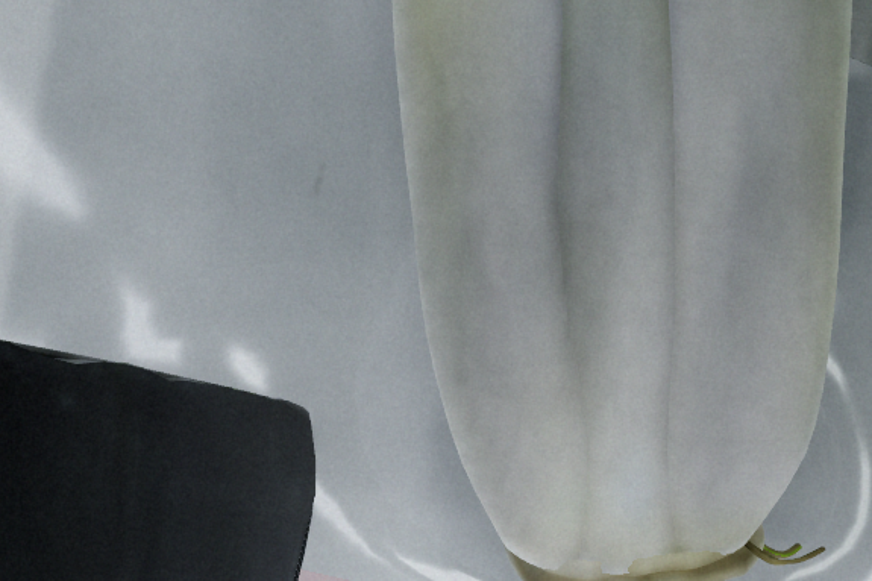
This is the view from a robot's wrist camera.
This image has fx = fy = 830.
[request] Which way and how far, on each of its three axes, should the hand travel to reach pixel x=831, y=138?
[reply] 2.1cm to the right; 2.1cm up; 1.4cm forward
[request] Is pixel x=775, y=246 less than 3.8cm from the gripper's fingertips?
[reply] yes
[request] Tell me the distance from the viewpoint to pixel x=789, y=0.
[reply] 8.3cm
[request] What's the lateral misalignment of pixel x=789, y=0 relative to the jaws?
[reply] 1.5cm to the right
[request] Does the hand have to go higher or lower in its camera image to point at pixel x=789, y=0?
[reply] up
